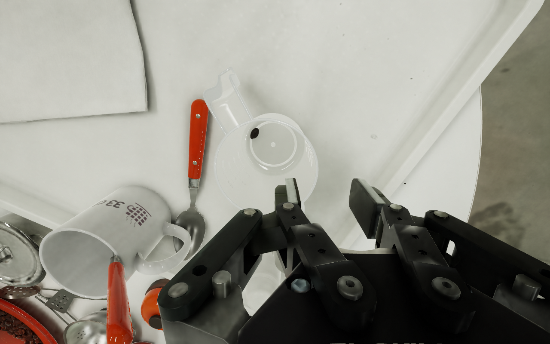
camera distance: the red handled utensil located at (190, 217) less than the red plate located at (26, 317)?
Yes

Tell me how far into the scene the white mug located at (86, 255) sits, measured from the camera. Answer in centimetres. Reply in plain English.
The camera sees the white mug located at (86, 255) at a depth of 27.2 centimeters.

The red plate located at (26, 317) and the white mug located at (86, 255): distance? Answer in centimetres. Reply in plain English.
As the crow flies, the red plate located at (26, 317) to the white mug located at (86, 255) is 23.2 centimeters.

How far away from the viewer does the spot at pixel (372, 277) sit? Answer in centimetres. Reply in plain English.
The image puts the spot at pixel (372, 277) at a depth of 8.2 centimeters.

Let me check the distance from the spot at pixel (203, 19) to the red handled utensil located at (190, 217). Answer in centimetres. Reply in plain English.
The red handled utensil located at (190, 217) lies at a distance from the spot at pixel (203, 19) of about 21.7 centimeters.

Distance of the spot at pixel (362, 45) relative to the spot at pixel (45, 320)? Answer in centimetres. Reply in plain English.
The Euclidean distance from the spot at pixel (45, 320) to the spot at pixel (362, 45) measures 60.6 centimeters.

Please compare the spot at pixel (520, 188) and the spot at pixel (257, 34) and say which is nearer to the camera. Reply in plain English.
Of the spot at pixel (520, 188) and the spot at pixel (257, 34), the one in front from the camera's view is the spot at pixel (257, 34).

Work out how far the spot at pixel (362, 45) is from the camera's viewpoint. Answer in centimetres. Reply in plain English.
The spot at pixel (362, 45) is at a depth of 23.5 centimeters.

